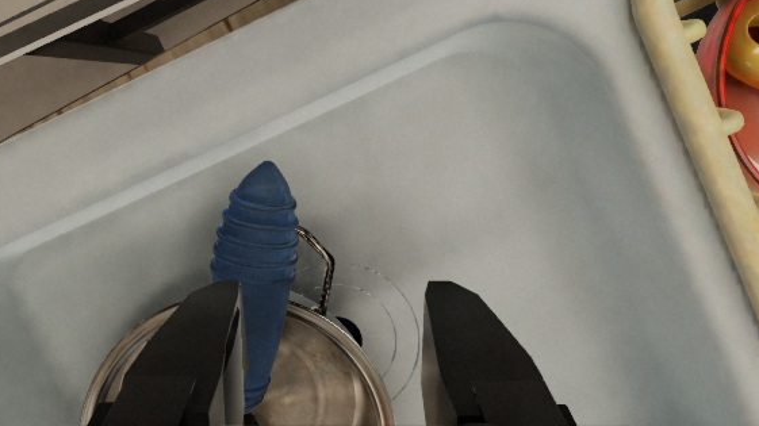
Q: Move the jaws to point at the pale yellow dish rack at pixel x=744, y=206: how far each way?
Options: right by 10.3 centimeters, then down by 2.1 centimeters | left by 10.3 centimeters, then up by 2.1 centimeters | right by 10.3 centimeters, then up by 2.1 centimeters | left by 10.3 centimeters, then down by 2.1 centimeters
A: right by 10.3 centimeters, then up by 2.1 centimeters
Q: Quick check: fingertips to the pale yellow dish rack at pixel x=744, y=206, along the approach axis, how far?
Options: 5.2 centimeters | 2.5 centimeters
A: 2.5 centimeters
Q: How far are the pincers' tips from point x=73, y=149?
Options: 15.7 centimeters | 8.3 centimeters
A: 8.3 centimeters
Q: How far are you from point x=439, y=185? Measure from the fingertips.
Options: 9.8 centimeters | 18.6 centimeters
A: 9.8 centimeters
